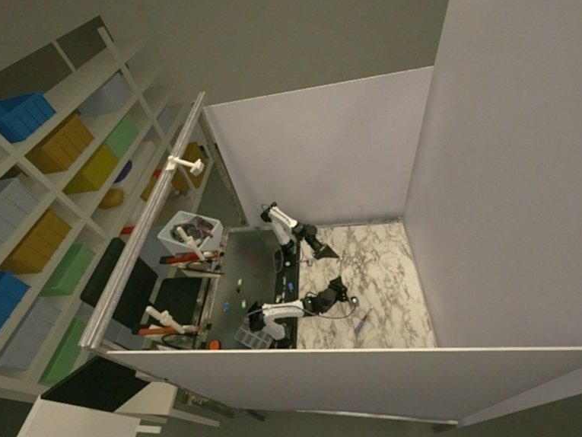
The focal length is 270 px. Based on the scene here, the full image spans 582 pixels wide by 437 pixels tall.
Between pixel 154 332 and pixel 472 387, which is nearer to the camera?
pixel 472 387

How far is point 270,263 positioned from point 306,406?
89.9 centimetres

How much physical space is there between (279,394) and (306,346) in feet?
1.659

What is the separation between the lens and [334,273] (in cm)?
170.6

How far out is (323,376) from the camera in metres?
0.692

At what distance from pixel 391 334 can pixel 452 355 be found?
0.961m

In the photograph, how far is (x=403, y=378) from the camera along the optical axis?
67.4 centimetres

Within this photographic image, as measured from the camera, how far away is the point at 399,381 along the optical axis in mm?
694

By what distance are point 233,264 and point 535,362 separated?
161.9cm

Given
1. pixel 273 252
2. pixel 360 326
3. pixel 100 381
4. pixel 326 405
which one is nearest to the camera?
pixel 100 381

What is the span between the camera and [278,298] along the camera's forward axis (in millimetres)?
1640

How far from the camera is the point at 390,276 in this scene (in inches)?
64.30

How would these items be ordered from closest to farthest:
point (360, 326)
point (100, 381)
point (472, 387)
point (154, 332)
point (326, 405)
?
point (472, 387), point (100, 381), point (326, 405), point (360, 326), point (154, 332)

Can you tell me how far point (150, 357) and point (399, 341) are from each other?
1.218 meters

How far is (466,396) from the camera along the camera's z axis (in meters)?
0.791

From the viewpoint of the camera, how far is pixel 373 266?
1702 millimetres

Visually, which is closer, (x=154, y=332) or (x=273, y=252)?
(x=154, y=332)

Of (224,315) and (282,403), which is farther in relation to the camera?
(224,315)

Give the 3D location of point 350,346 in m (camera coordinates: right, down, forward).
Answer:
(0.312, 0.676, 1.390)

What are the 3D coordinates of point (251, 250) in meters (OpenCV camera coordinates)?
(-0.298, 0.231, 1.947)

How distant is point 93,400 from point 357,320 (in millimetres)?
1226

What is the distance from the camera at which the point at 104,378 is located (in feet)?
2.559

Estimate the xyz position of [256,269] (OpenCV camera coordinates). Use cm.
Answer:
(-24.2, 35.4, 181.9)
